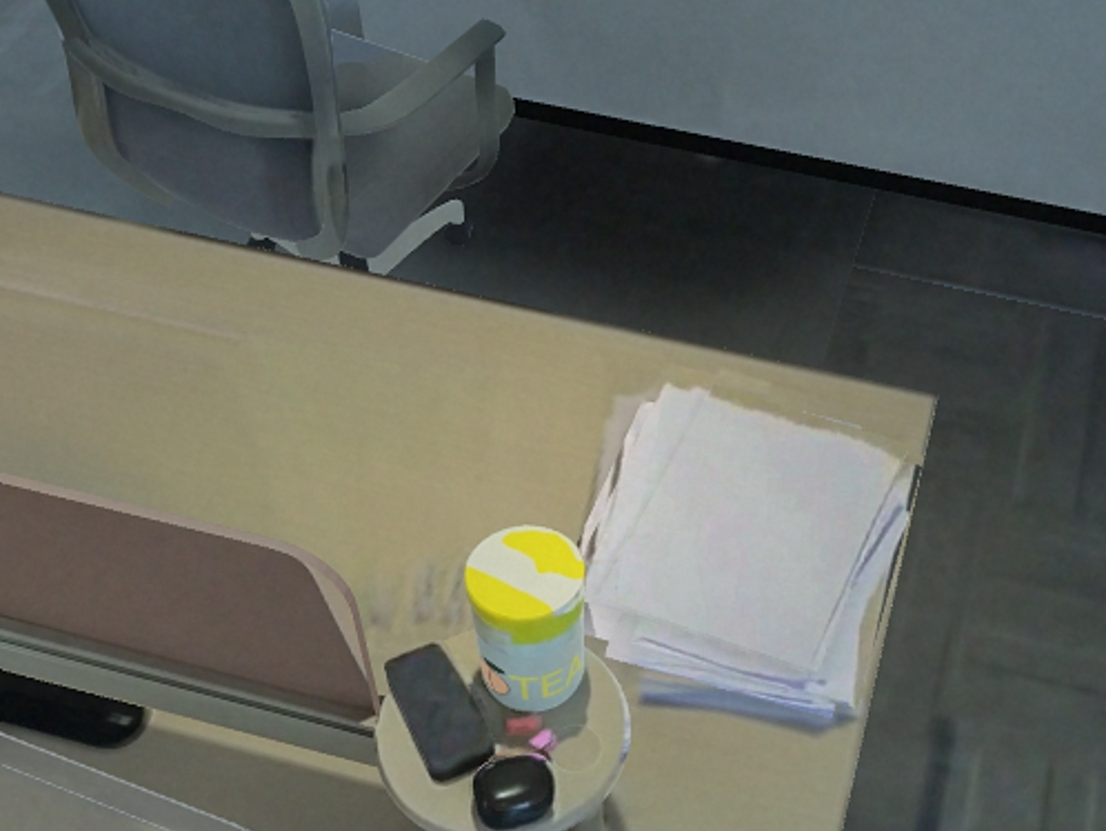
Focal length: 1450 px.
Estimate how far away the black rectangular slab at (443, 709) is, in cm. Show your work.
Actual size ≈ 5.2 cm
Opposite edges: (406, 726), (473, 696)
Apparent size = √((473 − 406)² + (726 − 696)²) = 73 px
Distance from the camera = focal length × actual size / apparent size = 1450 × 5.2 / 73 = 103.3 cm
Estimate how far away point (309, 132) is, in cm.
194.8
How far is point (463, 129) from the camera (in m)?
2.26
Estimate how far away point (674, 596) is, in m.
1.32
